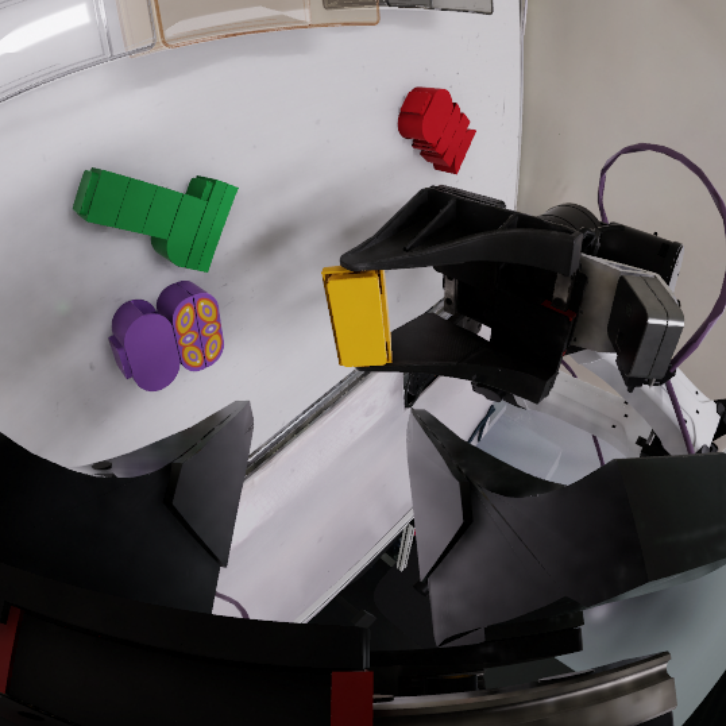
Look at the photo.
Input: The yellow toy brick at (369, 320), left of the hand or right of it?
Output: right
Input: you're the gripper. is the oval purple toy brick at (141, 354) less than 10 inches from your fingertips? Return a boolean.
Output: True
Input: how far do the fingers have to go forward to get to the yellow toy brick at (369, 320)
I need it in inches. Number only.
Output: 3.4
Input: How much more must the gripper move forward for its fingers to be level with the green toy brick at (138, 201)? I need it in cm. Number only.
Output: 13.7
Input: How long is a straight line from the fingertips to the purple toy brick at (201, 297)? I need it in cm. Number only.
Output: 18.9
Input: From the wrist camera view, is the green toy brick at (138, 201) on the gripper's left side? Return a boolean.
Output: True
